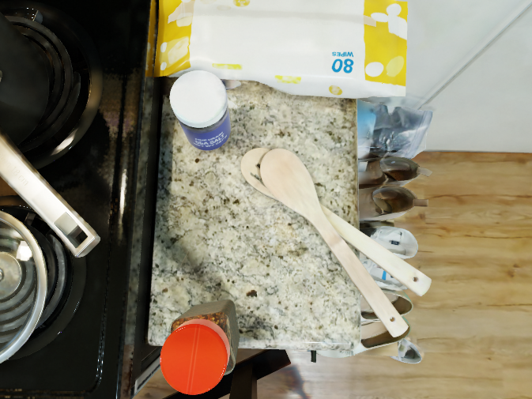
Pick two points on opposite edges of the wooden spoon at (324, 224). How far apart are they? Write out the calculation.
Actual size ≈ 29.6 cm
Edge pixels: (267, 153), (407, 328)
Apparent size = √((407 − 267)² + (328 − 153)²) = 224 px
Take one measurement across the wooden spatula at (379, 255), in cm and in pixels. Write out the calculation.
Actual size ≈ 15.2 cm
Edge pixels: (329, 221), (428, 289)
Apparent size = √((428 − 329)² + (289 − 221)²) = 120 px
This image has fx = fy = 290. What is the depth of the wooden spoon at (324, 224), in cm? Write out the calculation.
Distance from the camera = focal length × actual size / apparent size = 290 × 29.6 / 224 = 38.3 cm
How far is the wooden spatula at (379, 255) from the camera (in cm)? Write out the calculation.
Distance from the camera = focal length × actual size / apparent size = 290 × 15.2 / 120 = 36.7 cm
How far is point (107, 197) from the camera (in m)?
0.344
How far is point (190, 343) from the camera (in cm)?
23.5
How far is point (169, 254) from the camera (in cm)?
39.1
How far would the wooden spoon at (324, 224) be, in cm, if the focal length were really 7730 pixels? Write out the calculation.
Distance from the camera = focal length × actual size / apparent size = 7730 × 29.6 / 224 = 1021.5 cm
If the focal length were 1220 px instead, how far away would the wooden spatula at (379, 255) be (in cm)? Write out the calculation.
Distance from the camera = focal length × actual size / apparent size = 1220 × 15.2 / 120 = 154.5 cm
